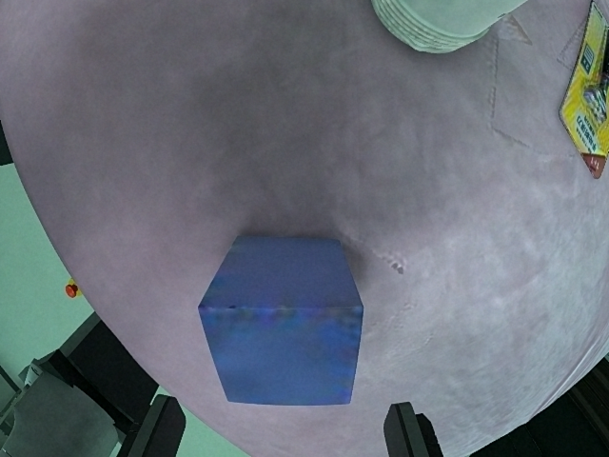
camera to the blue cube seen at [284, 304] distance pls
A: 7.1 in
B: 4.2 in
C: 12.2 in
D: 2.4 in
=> B
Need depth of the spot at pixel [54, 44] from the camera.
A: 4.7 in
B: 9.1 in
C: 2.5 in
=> A
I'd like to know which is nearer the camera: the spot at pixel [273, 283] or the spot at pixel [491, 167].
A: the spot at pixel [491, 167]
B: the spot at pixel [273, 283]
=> B
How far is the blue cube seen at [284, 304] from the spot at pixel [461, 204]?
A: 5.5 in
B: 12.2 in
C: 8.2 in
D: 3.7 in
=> A
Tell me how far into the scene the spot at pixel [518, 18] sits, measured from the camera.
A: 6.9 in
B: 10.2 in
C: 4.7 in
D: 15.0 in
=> C
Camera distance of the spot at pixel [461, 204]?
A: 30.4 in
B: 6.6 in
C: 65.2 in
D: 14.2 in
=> B
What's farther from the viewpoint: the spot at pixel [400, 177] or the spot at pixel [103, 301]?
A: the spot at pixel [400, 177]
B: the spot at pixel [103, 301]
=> B
